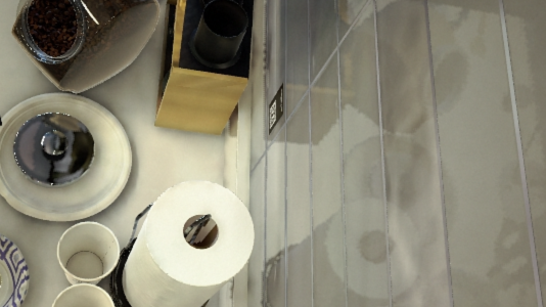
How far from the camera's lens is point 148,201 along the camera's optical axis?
1261mm

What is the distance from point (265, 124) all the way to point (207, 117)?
0.528 ft

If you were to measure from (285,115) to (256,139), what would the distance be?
0.558 ft

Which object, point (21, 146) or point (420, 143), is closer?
point (420, 143)

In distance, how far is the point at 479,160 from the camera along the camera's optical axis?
524 millimetres

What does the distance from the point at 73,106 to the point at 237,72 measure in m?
0.304

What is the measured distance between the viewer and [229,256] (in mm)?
920

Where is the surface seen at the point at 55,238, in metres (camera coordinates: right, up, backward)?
(-0.344, -0.135, -1.195)

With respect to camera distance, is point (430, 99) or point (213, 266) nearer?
point (430, 99)

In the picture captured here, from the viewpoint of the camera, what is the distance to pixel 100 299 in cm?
109.7

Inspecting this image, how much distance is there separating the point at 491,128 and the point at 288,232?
479 millimetres

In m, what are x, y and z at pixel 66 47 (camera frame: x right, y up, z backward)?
(-0.332, 0.171, -1.222)

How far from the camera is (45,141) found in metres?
1.207

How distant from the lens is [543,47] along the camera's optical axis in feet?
1.527

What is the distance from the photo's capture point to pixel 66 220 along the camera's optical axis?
3.906 ft

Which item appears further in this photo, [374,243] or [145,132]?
[145,132]

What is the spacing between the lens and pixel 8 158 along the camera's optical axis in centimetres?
121.9
